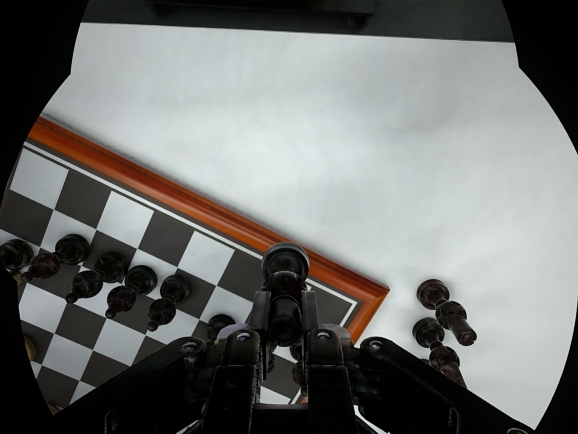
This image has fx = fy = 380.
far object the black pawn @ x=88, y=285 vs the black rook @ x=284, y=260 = black pawn
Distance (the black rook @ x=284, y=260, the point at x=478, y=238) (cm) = 22.0
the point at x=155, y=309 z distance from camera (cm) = 30.0
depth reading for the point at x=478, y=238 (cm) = 35.4
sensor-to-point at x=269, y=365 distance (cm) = 31.2
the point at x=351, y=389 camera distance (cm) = 13.1
